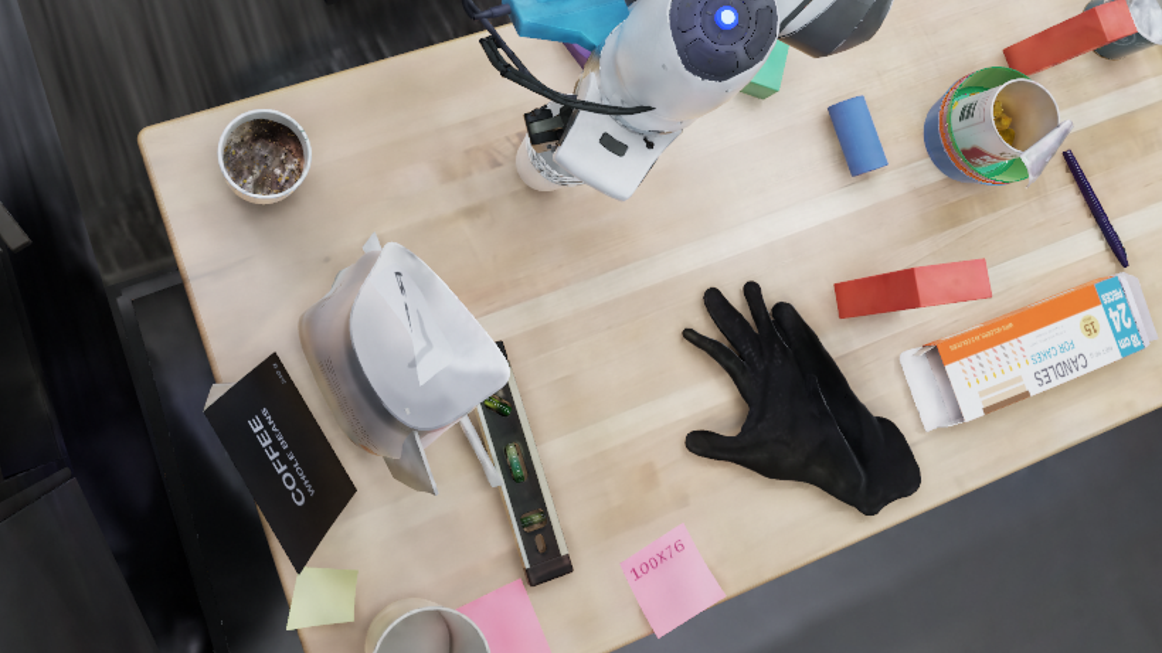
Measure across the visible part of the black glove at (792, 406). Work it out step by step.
Actual size ≈ 14.8 cm
Edge pixels: (729, 461), (838, 367)
Size in the image = sqrt((838 - 729)^2 + (461 - 367)^2) = 144 px
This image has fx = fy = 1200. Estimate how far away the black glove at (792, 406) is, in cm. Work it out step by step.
Depth = focal length * actual size / size in the image = 1200 * 14.8 / 144 = 123.3 cm
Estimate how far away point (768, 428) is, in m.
1.149
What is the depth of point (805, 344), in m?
1.185
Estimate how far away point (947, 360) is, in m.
1.205
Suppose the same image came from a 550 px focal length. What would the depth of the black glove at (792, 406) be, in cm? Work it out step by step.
Depth = focal length * actual size / size in the image = 550 * 14.8 / 144 = 56.5 cm
